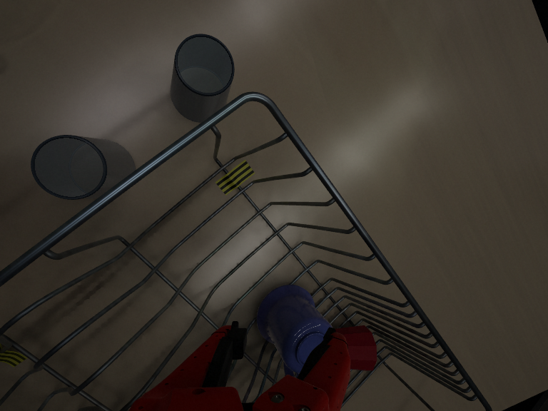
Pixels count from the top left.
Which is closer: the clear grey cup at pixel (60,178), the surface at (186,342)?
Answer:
the clear grey cup at pixel (60,178)
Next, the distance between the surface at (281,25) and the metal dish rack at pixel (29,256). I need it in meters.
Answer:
approx. 0.248 m
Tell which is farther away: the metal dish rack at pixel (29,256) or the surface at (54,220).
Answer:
the surface at (54,220)
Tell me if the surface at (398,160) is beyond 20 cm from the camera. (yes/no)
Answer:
yes
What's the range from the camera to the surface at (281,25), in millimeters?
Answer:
approx. 247 mm
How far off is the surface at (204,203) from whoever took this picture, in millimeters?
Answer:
approx. 244 mm
